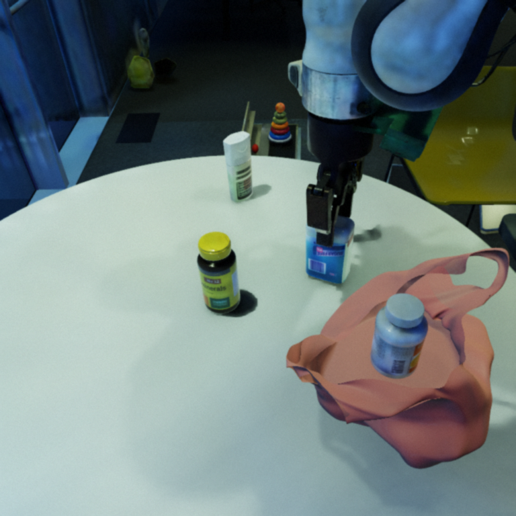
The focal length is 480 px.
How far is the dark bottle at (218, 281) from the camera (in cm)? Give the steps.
Real size ≈ 4.9 cm
Edge pixels: (200, 284), (238, 279)
Size in pixels = √((238 − 200)² + (284 − 279)²) = 38 px
Distance from the camera = focal length × real size / size in pixels = 480 × 4.9 / 38 = 61.9 cm
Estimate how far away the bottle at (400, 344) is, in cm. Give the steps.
Real size ≈ 5.3 cm
Edge pixels: (372, 338), (421, 349)
Size in pixels = √((421 − 372)² + (349 − 338)²) = 50 px
Distance from the camera = focal length × real size / size in pixels = 480 × 5.3 / 50 = 50.9 cm
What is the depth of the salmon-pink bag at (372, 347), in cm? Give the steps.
Real size ≈ 18.9 cm
Edge pixels: (304, 339), (492, 362)
Size in pixels = √((492 − 304)² + (362 − 339)²) = 189 px
Distance from the camera = focal length × real size / size in pixels = 480 × 18.9 / 189 = 48.0 cm
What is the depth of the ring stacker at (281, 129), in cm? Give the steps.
Real size ≈ 15.6 cm
Edge pixels: (277, 144), (286, 112)
Size in pixels = √((286 − 277)² + (144 − 112)²) = 33 px
Distance from the camera = focal length × real size / size in pixels = 480 × 15.6 / 33 = 226.9 cm
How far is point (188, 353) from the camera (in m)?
0.600
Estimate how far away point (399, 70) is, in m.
0.349
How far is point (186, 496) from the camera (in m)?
0.470
